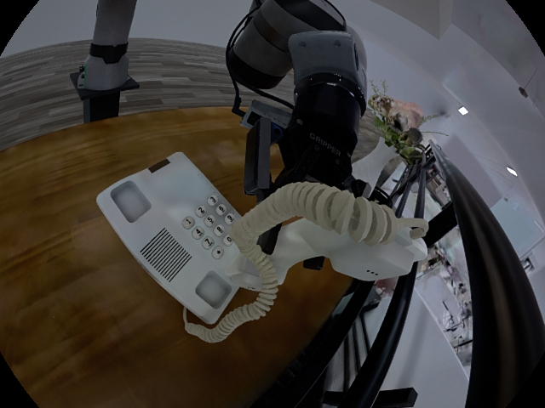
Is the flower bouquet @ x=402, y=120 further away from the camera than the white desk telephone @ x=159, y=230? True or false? true
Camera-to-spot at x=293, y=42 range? The depth of the spot at x=293, y=42 is 16.2 cm.
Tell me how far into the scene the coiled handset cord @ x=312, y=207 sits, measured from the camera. In this image, the depth of the coiled handset cord @ x=312, y=207 is roughly 6.5 cm.
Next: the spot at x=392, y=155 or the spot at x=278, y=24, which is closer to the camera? In this photo, of the spot at x=392, y=155 and the spot at x=278, y=24, the one closer to the camera is the spot at x=278, y=24.
